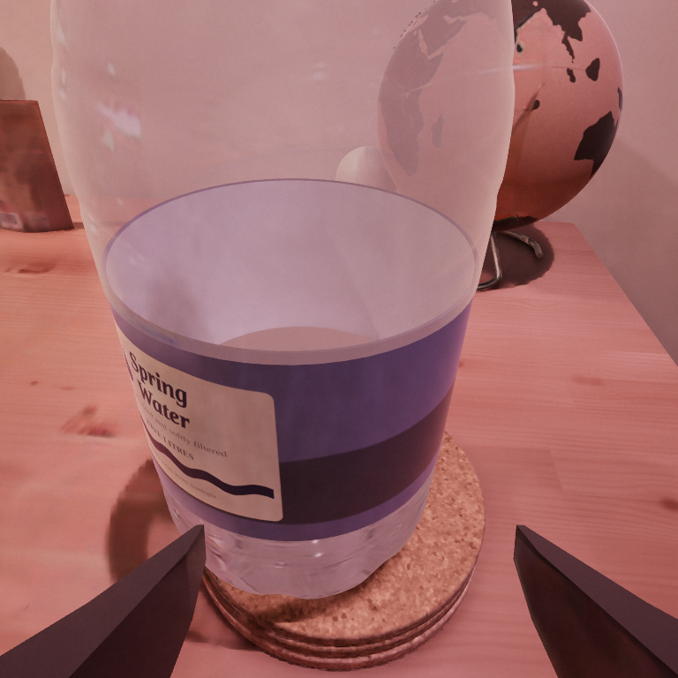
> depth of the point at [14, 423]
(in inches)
15.8 in.
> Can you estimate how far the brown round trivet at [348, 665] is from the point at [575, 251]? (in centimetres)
57.9 cm.
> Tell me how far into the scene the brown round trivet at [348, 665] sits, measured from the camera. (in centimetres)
26.5 cm.
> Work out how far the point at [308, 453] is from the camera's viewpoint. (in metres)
0.179 m.
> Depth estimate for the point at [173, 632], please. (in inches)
4.4 in.
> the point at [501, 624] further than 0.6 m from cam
No.
